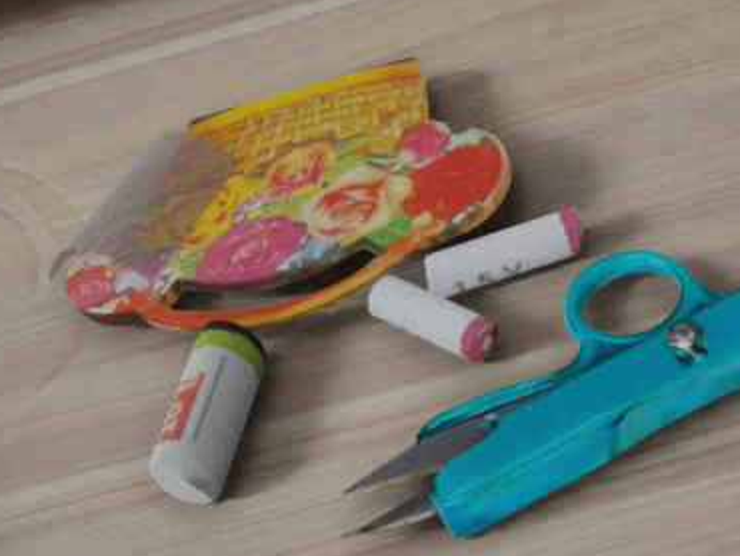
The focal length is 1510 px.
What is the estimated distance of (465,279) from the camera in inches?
13.64

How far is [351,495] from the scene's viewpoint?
12.11 inches

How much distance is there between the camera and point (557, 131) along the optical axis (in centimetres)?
38.5

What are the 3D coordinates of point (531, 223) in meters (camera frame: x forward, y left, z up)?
(0.347, -0.037, 0.013)

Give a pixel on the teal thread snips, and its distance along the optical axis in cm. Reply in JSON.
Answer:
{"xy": [541, 423], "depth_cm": 29.9}

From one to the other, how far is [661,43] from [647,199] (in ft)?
0.200

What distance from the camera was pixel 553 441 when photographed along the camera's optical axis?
29.6cm

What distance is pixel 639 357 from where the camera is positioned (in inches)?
11.98

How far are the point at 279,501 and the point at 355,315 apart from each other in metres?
0.055

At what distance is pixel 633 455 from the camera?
304 millimetres

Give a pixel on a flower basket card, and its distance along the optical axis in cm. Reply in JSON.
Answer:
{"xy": [307, 143], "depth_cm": 39.4}

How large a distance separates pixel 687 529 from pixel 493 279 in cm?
8.5

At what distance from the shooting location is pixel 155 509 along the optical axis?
0.332 metres

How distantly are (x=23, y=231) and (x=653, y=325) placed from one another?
0.182 m

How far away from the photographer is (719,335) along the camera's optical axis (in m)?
0.302

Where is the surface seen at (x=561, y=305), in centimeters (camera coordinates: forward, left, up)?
(34.1, -4.3, -0.6)

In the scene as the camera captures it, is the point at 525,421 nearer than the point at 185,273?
Yes
